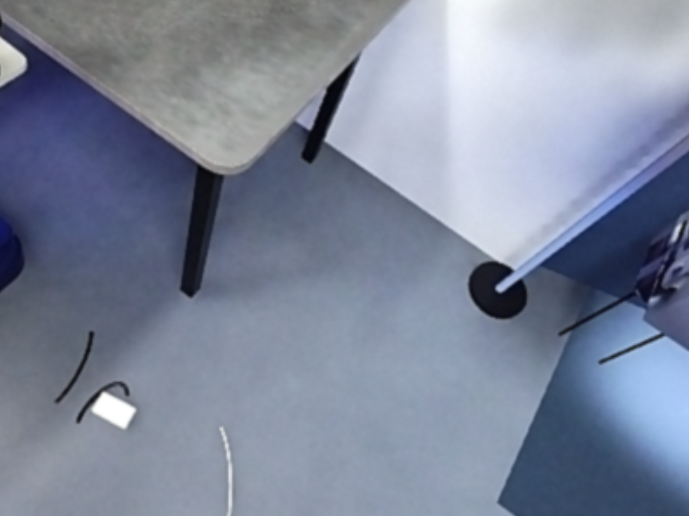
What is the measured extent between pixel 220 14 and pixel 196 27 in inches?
2.27

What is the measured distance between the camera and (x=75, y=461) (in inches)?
54.04

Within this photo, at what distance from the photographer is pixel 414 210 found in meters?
1.964

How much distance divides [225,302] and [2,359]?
0.565 meters

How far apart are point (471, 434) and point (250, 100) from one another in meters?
1.113

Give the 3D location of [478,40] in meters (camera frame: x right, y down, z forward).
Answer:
(0.308, -0.509, 1.444)

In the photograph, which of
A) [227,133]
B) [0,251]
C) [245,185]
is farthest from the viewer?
[245,185]

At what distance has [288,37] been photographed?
1.102 meters

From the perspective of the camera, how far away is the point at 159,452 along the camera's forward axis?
1.435m

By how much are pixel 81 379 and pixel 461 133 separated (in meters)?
1.164

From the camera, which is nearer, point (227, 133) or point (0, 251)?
point (227, 133)

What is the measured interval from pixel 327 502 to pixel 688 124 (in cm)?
116.4

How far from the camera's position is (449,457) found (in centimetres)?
164.5

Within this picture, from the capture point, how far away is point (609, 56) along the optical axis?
132.2 cm

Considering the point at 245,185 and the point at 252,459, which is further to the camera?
the point at 245,185

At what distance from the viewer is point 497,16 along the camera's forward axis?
1.377 m

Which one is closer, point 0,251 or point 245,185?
point 0,251

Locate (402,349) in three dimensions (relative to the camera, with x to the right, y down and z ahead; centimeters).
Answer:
(15.3, 25.1, 174.0)

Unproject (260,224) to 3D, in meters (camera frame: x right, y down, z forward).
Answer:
(-0.251, -0.102, 1.781)

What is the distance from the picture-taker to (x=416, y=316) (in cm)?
179.8

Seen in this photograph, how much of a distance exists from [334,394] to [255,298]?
330 millimetres

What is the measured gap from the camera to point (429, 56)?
5.062 feet

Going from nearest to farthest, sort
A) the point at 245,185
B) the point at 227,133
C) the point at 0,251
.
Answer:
the point at 227,133, the point at 0,251, the point at 245,185
